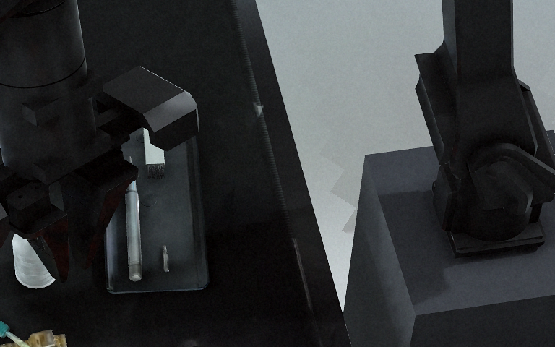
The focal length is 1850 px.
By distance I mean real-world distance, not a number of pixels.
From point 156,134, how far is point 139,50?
0.843 ft

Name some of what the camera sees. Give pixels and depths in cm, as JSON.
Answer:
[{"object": "silver precision screwdriver", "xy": [134, 210], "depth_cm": 124.5}, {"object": "white brush", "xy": [156, 159], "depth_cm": 127.8}, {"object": "teal swab stick", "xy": [4, 333], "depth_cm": 118.3}]

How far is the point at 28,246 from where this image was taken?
1.189 m

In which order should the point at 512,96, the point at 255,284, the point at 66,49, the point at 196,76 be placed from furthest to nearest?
the point at 196,76, the point at 255,284, the point at 512,96, the point at 66,49

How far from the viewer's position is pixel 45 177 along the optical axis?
1.060 metres

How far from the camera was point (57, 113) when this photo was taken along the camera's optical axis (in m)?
1.046

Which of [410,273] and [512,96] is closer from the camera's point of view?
[512,96]

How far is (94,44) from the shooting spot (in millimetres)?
1355

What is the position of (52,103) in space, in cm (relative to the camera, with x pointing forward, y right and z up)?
(104.1, -12.7, 3.9)

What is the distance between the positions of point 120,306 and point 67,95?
0.209m

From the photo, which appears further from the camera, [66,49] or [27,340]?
[27,340]

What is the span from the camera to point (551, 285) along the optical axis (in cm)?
124.3

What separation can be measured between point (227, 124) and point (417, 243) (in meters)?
0.164

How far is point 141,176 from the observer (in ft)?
4.185

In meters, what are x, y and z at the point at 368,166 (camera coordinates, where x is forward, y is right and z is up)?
(1.300, 0.064, 0.005)

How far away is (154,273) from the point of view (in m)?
1.224

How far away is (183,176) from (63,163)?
8.69 inches

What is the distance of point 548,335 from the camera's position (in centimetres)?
127.6
